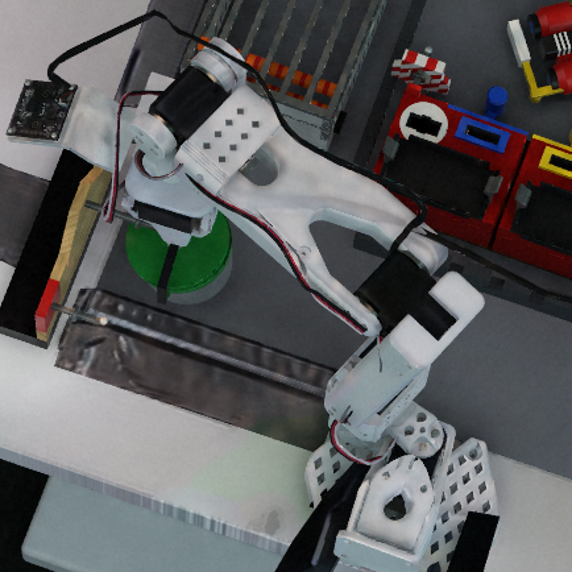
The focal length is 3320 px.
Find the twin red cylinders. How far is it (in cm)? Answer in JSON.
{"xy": [547, 28], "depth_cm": 191.4}
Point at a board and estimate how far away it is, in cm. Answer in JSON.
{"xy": [69, 227], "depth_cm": 182.0}
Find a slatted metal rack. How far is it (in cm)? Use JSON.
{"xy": [316, 121], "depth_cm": 186.5}
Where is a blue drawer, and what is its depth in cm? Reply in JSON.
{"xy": [493, 95], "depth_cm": 189.0}
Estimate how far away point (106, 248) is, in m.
1.890
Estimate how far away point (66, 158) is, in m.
1.893
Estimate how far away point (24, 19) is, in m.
1.939
